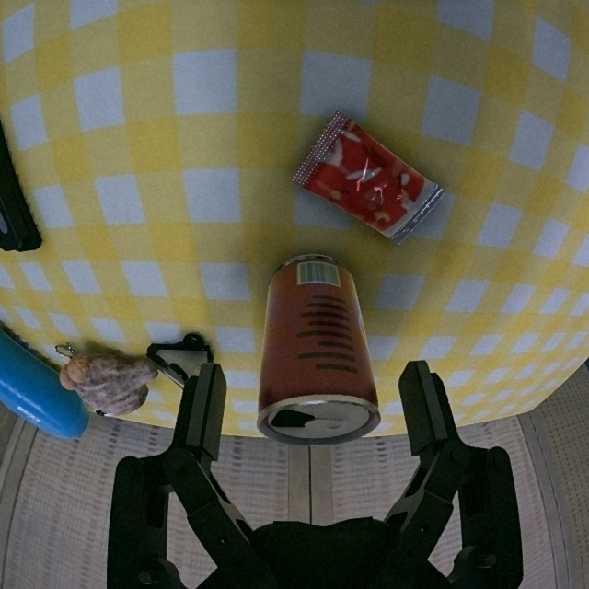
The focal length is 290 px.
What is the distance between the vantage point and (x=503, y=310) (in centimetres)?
18.7

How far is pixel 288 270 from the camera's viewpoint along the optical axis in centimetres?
15.0

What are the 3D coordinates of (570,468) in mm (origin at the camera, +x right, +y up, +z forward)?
(567, -359, 323)

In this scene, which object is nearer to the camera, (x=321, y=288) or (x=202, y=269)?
(x=321, y=288)

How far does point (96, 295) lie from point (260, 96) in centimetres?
17.3

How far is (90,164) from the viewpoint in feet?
0.377

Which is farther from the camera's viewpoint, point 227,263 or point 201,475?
point 227,263

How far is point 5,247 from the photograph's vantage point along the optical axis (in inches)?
4.77

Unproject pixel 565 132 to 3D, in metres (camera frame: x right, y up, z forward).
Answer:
(0.151, 0.090, 0.092)

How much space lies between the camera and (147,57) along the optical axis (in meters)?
0.084

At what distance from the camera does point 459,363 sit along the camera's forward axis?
237 mm

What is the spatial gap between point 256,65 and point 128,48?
0.060 meters

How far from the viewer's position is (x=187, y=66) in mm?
89

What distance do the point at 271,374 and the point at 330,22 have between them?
14.4 cm

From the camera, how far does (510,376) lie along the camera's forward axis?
0.265 meters

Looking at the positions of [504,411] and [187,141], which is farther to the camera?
[504,411]

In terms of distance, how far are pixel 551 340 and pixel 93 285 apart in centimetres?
42.3
